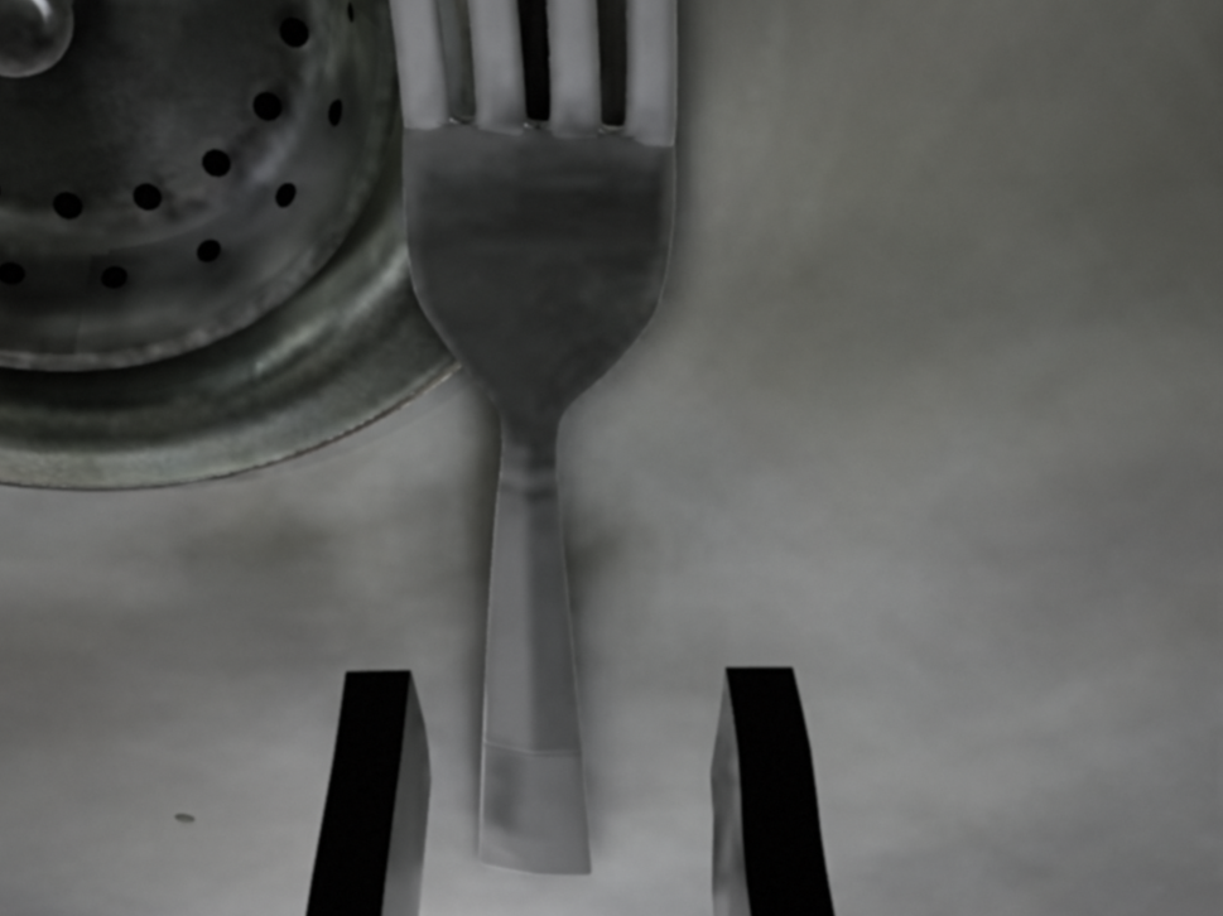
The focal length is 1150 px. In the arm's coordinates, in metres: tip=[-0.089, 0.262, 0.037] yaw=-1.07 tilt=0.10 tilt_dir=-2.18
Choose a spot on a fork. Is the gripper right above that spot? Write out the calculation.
Fork: pixel (578, 194)
Going straight down, the gripper lands at: (562, 549)
Error right in the image ≈ 0.003 m
Error up in the image ≈ 0.045 m
Image right, in the arm's axes = (cos(yaw), sin(yaw)) = (cos(-1.07), sin(-1.07)) = (0.480, -0.877)
Image up, in the arm's axes = (-sin(yaw), cos(yaw)) = (0.877, 0.480)
Move = error right × image right + error up × image up = 0.003 × (0.480, -0.877) + 0.045 × (0.877, 0.480) = (0.041, 0.019) m
Goal = tip + move = (-0.089, 0.262) + (0.041, 0.019) = (-0.048, 0.281) m
Length of the move = √(0.041² + 0.019²) = 0.045 m
Lined up (within 0.02 m)? 0.045 ≥ 0.02, so no
